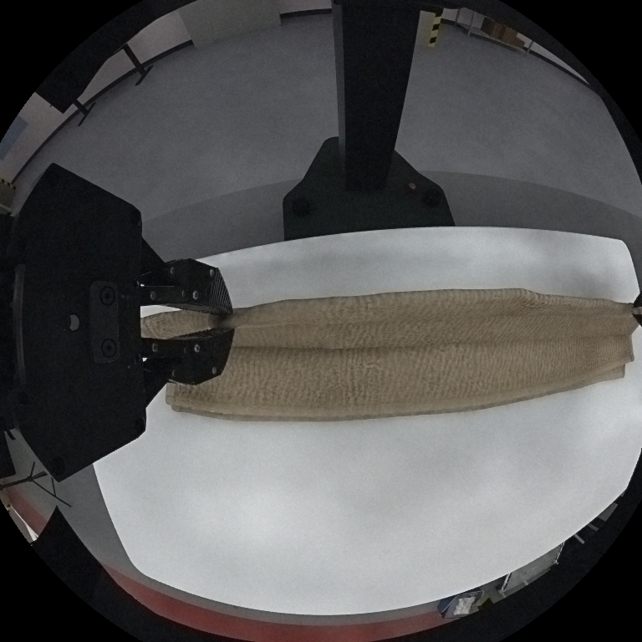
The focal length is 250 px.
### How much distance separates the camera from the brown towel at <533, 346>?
Roughly 0.246 m

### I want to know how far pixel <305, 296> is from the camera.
Roughly 0.289 m

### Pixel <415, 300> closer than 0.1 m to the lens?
No

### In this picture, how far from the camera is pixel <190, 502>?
Roughly 0.262 m

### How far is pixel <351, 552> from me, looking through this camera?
Roughly 0.236 m

